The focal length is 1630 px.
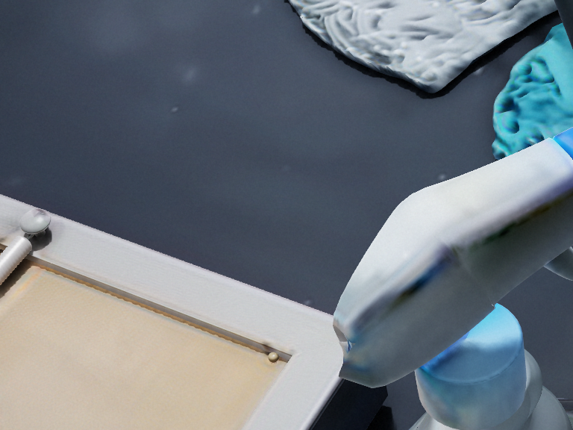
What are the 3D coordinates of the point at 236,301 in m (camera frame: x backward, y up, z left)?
(-0.579, -0.031, 0.018)

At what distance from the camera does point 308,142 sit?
2.260 feet

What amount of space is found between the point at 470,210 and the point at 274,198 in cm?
28.0

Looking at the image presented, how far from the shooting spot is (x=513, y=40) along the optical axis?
2.333 ft

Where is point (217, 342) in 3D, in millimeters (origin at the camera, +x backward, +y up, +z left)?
(-573, -45, 24)

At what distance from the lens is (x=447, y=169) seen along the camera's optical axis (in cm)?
66.5

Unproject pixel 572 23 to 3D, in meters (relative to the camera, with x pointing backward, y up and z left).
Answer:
(-0.563, 0.066, -0.099)

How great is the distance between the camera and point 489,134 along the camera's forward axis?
675mm

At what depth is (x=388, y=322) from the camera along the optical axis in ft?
1.29

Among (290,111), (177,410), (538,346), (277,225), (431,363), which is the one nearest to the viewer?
(431,363)

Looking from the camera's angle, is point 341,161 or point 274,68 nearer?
point 341,161

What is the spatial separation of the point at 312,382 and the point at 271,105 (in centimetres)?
19.0

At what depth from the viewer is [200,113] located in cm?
71.2

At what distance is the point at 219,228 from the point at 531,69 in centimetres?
14.8

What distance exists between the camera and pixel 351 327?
39.0 cm

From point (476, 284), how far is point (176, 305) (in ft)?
0.67

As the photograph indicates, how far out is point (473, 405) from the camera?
429mm

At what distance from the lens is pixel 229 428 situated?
54.7 centimetres

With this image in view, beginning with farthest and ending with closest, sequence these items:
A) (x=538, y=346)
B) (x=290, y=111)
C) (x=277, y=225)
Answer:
(x=290, y=111)
(x=277, y=225)
(x=538, y=346)

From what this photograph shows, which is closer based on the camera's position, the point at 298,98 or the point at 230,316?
the point at 230,316

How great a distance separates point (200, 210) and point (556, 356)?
16.4cm

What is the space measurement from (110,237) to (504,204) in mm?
246

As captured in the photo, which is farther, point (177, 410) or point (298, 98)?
point (298, 98)
